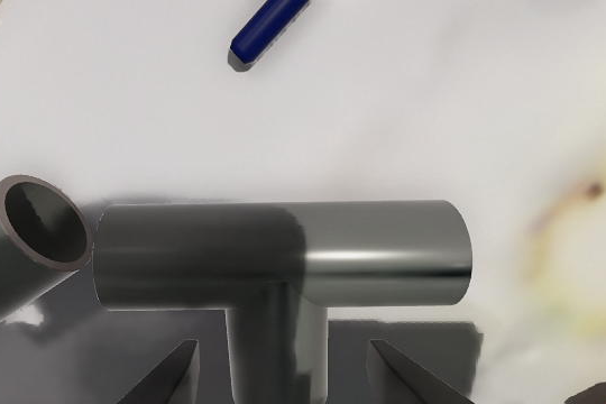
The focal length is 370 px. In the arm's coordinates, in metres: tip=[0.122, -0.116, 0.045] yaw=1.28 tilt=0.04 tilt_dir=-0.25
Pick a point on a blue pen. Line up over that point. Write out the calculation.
Blue pen: pixel (265, 30)
Spot straight below the gripper: (279, 321)
Gap right in the picture: about -0.006 m
Gap up in the picture: about 0.089 m
Picture right, in the arm's axes = (cos(yaw), sin(yaw)) = (cos(1.28), sin(1.28)) = (0.287, 0.958)
Picture up, in the arm's axes = (-sin(yaw), cos(yaw)) = (-0.958, 0.287)
Move = gap right * picture right + gap up * picture up = -0.006 * (0.287, 0.958) + 0.089 * (-0.958, 0.287) = (-0.087, 0.020) m
Goal = tip + move = (0.122, -0.116) + (-0.087, 0.020) = (0.035, -0.096) m
Distance to move = sqrt((-0.087)^2 + 0.020^2) = 0.089 m
Lined up to begin with (within 0.02 m)? 0.089 >= 0.02, so no
